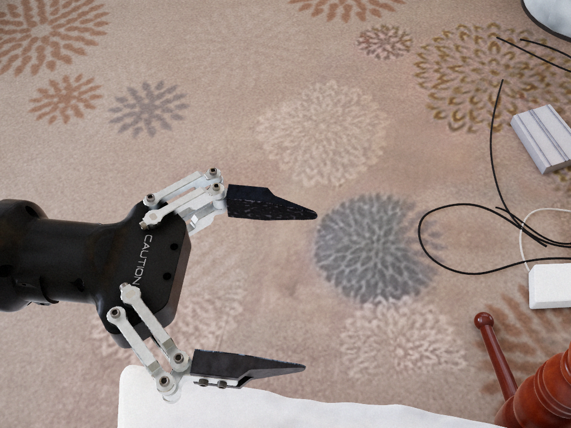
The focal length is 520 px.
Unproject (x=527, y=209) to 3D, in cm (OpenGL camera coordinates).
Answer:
(72.6, 1.3, -155.3)

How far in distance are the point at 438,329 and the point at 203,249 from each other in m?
0.69

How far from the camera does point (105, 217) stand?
5.294 feet

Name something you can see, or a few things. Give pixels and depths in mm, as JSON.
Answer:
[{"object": "grooved rectangular box", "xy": [549, 139], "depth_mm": 1654}]

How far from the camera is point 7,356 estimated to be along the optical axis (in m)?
1.37

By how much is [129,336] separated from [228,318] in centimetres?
115.5

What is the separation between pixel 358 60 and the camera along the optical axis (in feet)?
6.47

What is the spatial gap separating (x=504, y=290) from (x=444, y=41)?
106.3 centimetres

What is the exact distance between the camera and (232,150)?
1.75 metres

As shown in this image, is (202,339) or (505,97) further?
(505,97)

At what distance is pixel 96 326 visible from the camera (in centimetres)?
140.8

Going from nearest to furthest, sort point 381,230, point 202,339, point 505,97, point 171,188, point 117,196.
point 171,188
point 202,339
point 381,230
point 117,196
point 505,97

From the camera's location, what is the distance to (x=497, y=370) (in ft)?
3.93

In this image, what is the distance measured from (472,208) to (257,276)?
681 mm

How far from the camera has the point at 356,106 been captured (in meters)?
1.83

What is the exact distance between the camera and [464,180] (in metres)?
1.63

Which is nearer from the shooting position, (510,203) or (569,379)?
(569,379)

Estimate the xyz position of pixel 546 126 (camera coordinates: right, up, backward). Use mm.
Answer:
(851, 284, -1687)
